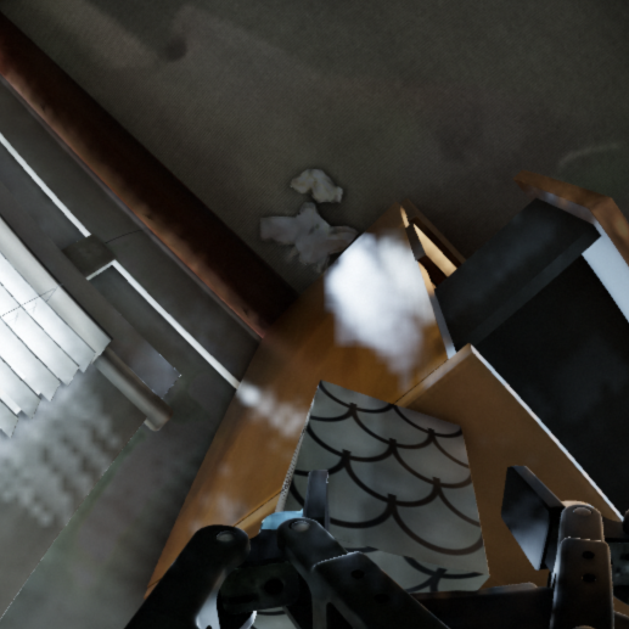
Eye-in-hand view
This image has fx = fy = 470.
what is distance of the larger crumpled tissue at (310, 234) to the camera
Answer in a sentence. Answer: The larger crumpled tissue at (310, 234) lies at roughly 105.7 cm from the camera.
What's the depth to point (583, 612)? Answer in a sentence. Answer: The distance from the camera to point (583, 612) is 6.2 cm.
Depth check: is the smaller crumpled tissue at (323, 186) in front of the blind slat at (16, 346) from the camera's point of view? Answer: No.
Need the farther of point (419, 523) and point (215, 168) from the camera. Answer in a sentence. Answer: Of point (419, 523) and point (215, 168), the camera is farther from point (215, 168).
Estimate depth: point (422, 273). Answer in a sentence. Answer: From where the picture was taken, point (422, 273) is about 52.1 cm away.
Tell me the distance between the blind slat at (16, 346) and point (422, 273). Answer in a sentence. Answer: A string stretched from the blind slat at (16, 346) to point (422, 273) would measure 50.9 cm.
For this image, determine the depth of point (240, 185). Answer in a sentence. Answer: Point (240, 185) lies at roughly 107.3 cm from the camera.
How far are the larger crumpled tissue at (310, 234) and point (38, 16) from each other? Answer in a sentence. Answer: The 3D distance between the larger crumpled tissue at (310, 234) and point (38, 16) comes to 98.6 cm.
